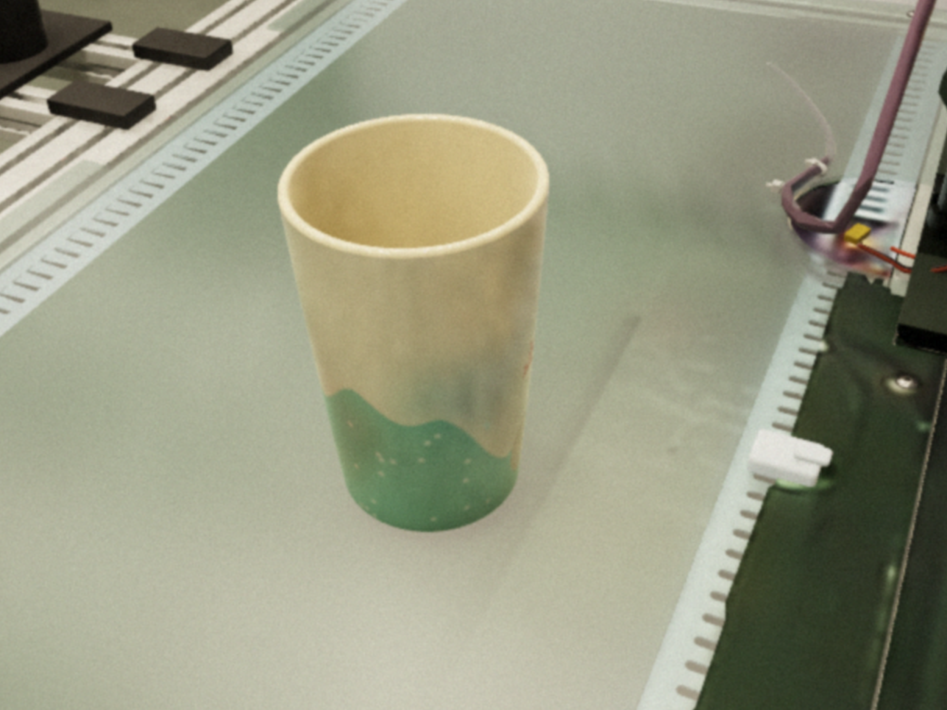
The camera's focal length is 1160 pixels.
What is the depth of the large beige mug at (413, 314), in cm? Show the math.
Actual size ≈ 15.6 cm
Opposite edges: (413, 114), (413, 530)
Size in pixels = 530 - 114 = 416 px
Distance from the camera = focal length × actual size / size in pixels = 1160 × 15.6 / 416 = 43.5 cm
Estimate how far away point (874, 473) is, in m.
0.460
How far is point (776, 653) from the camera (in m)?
0.396
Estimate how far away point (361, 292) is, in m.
0.369
